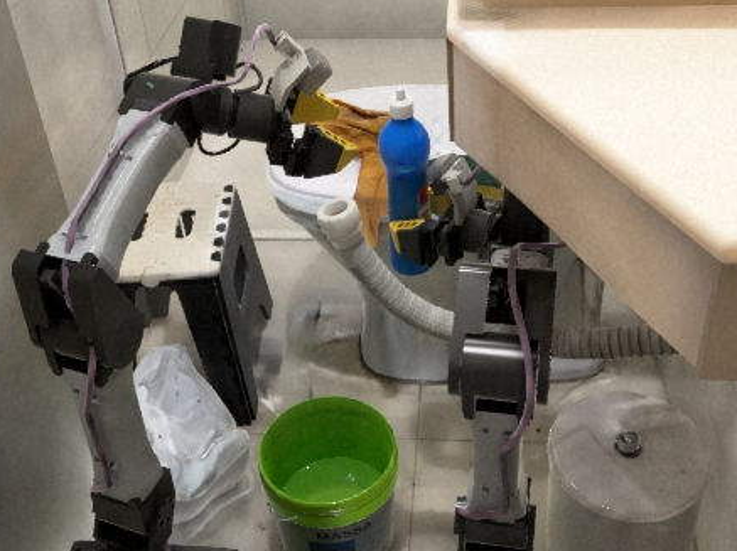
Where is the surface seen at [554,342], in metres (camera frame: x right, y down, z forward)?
(0.215, 0.077, 1.089)

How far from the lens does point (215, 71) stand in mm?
1033

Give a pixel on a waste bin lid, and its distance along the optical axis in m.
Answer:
(609, 450), 1.236 m

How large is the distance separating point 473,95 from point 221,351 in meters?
0.877

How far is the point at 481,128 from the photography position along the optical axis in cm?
76.2

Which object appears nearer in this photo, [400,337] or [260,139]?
[260,139]

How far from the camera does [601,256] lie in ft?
2.146

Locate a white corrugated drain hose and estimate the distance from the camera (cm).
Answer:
[402,305], 112.1 cm

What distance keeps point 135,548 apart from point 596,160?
29.27 inches

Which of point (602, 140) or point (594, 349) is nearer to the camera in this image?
point (602, 140)

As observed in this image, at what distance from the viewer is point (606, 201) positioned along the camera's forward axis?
2.046 feet

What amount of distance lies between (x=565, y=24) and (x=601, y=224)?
0.605ft

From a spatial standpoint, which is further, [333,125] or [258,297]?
[258,297]

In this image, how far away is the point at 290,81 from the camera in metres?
1.041

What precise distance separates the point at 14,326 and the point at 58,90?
1.760ft

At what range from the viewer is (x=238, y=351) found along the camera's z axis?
154.4cm

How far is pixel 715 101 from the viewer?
620 mm

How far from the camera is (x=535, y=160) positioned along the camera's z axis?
69.8cm

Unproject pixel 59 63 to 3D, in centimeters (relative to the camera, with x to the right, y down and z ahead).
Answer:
(-52.3, -36.0, 157.3)

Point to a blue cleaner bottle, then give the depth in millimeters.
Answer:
[408, 179], 1174 millimeters
